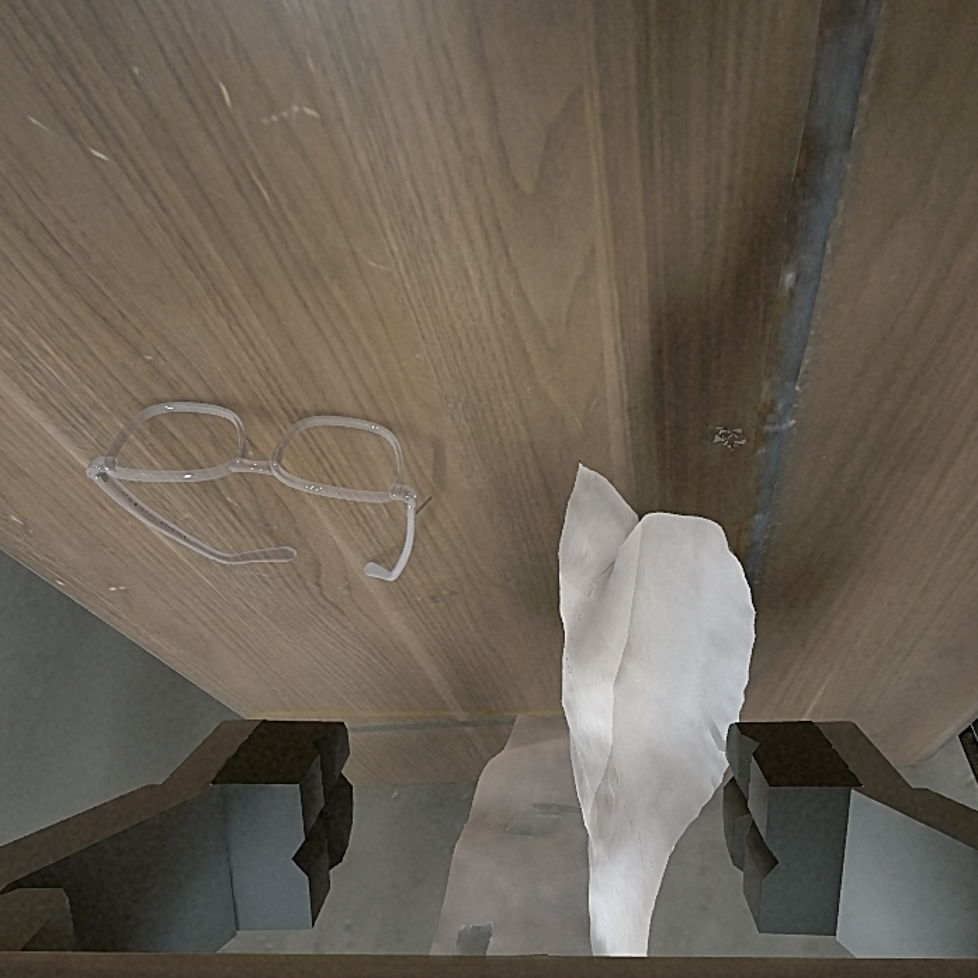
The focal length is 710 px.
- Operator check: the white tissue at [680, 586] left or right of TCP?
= right
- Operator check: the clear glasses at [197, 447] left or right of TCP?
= left
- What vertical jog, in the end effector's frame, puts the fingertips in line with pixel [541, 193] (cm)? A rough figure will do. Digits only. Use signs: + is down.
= -11
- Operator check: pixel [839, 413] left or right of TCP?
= right
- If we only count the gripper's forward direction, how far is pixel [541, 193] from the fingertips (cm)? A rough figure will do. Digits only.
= 19
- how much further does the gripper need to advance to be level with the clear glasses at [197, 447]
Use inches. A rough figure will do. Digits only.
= 9
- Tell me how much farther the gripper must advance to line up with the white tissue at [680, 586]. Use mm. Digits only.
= 43
